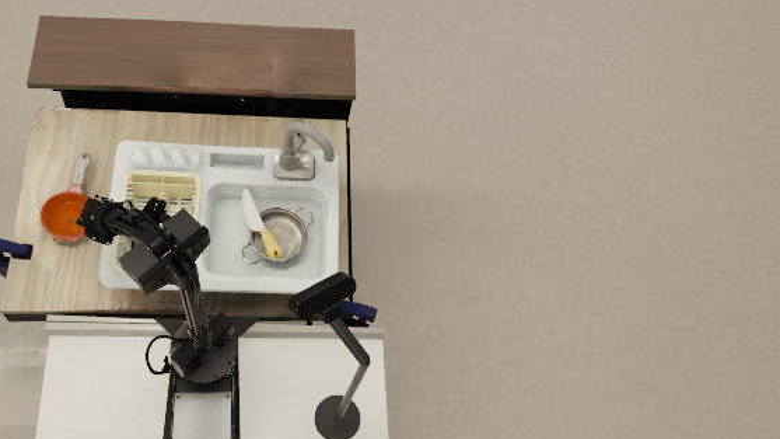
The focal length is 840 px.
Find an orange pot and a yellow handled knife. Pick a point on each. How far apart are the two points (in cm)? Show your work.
Orange pot: at (63, 215), depth ≈ 147.7 cm
Yellow handled knife: at (272, 244), depth ≈ 144.2 cm
Offset across the image ≈ 37.5 cm
Depth offset = 147.7 - 144.2 = 3.5 cm
Distance = √(offset across the image² + depth offset²) = √(37.5² + 3.5²) = 37.7 cm
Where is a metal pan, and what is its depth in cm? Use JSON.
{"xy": [283, 219], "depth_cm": 148.9}
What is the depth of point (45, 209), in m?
1.458
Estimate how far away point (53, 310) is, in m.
1.401
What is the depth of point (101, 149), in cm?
155.1
